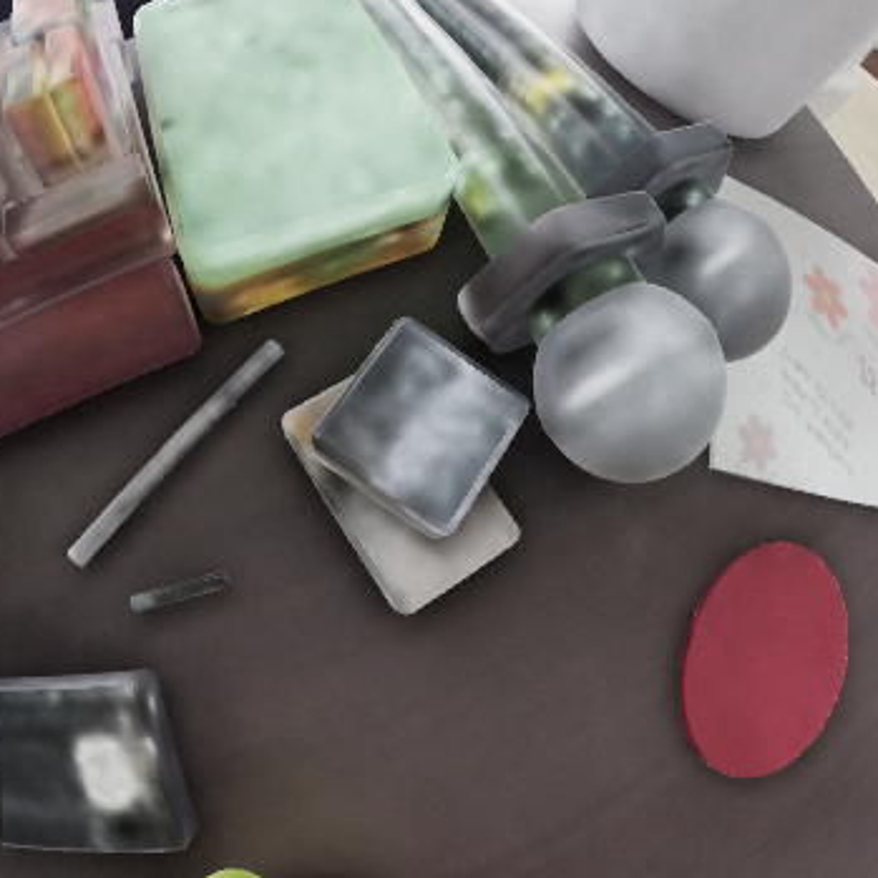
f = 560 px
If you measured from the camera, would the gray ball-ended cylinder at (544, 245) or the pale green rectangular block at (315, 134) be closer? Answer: gray ball-ended cylinder
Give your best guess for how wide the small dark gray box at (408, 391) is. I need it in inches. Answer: 1.6
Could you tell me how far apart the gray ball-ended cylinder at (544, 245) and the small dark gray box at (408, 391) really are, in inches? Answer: 1.9
